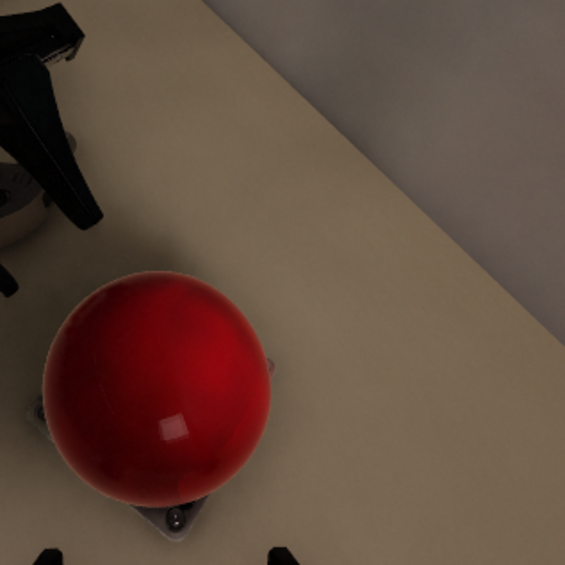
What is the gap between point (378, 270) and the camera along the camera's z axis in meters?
0.274

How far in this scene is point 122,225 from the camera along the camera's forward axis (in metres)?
0.236

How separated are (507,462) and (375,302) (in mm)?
91

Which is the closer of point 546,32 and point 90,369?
point 90,369

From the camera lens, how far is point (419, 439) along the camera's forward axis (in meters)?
0.225

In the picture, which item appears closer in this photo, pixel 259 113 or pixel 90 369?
pixel 90 369

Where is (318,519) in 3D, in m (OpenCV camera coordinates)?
(0.008, 0.100, 0.191)

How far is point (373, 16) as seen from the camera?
27.8cm

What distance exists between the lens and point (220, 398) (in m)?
0.132

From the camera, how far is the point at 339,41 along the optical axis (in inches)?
12.06

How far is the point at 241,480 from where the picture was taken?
18.8 centimetres

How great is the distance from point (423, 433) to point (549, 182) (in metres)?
0.144

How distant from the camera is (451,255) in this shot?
0.296 meters

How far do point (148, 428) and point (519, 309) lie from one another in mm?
240

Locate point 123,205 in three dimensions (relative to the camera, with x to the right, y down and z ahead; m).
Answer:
(-0.111, -0.054, 0.244)

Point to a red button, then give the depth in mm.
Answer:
(170, 348), 127 mm

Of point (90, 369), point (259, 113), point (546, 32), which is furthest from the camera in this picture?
point (259, 113)

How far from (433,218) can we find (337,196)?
0.212 feet
